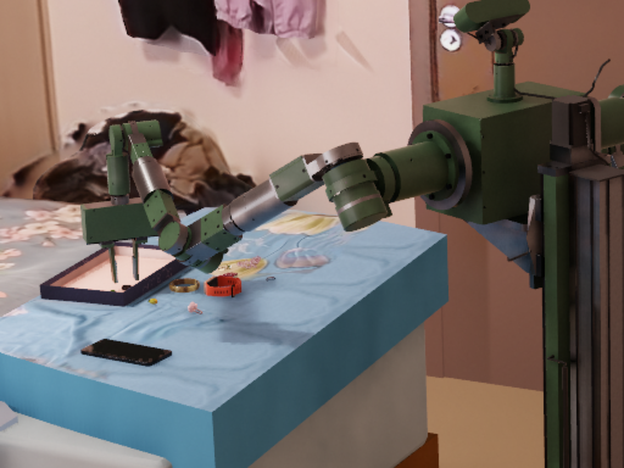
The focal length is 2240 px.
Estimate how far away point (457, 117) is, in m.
4.087
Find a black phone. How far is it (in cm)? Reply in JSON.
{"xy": [98, 350], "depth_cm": 414.3}
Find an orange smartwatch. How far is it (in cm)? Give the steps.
Position in the image: (233, 288)
Edges: (203, 285), (241, 287)
Apparent size = sqrt((241 - 203)^2 + (287 - 285)^2) = 38 px
Real size ≈ 7.4 cm
Distance = focal length * real size / apparent size = 2240 * 7.4 / 38 = 436.2 cm
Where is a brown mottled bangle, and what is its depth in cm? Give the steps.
Position in the image: (178, 289)
Edges: (169, 285), (199, 285)
Apparent size = 199 - 169 = 30 px
Real size ≈ 6.0 cm
Distance = focal length * real size / apparent size = 2240 * 6.0 / 30 = 448.0 cm
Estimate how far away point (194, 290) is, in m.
4.490
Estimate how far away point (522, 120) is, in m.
4.102
